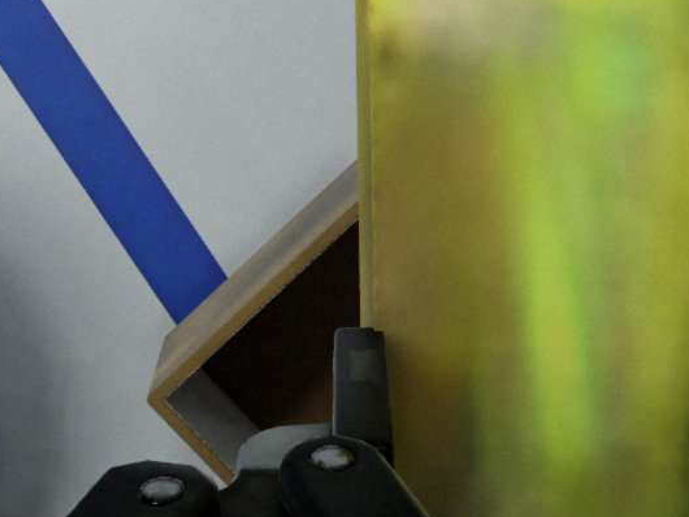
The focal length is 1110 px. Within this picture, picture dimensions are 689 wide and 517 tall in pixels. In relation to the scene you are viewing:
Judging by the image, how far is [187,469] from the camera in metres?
0.122

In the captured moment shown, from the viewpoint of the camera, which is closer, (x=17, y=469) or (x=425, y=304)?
(x=425, y=304)

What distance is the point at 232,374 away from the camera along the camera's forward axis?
14.81 inches

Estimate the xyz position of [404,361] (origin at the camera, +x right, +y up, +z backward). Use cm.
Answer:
(0.9, -1.5, -16.5)

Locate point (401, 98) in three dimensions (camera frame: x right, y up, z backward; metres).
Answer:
(0.008, 0.023, -0.160)

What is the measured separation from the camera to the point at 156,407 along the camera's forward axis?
256mm

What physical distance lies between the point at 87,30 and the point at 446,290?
243 mm

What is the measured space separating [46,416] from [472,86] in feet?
0.843

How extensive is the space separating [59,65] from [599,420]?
10.10 inches

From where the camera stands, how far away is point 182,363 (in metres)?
0.258

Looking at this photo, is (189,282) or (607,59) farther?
(189,282)

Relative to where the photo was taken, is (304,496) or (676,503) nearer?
(304,496)

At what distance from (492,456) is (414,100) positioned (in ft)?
0.179

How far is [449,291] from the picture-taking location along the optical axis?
0.539ft

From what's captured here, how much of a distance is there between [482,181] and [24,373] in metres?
0.251

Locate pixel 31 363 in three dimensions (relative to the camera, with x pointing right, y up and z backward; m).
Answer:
(-0.106, -0.035, -0.372)

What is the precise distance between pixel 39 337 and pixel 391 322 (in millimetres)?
236

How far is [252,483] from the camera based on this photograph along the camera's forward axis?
0.129 m

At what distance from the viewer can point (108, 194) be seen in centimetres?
37.3

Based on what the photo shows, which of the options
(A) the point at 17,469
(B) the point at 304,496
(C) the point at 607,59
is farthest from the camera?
(A) the point at 17,469

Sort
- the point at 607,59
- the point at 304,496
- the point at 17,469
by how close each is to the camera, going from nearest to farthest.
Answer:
1. the point at 304,496
2. the point at 607,59
3. the point at 17,469

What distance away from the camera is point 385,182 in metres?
0.162

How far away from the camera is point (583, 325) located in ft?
0.546
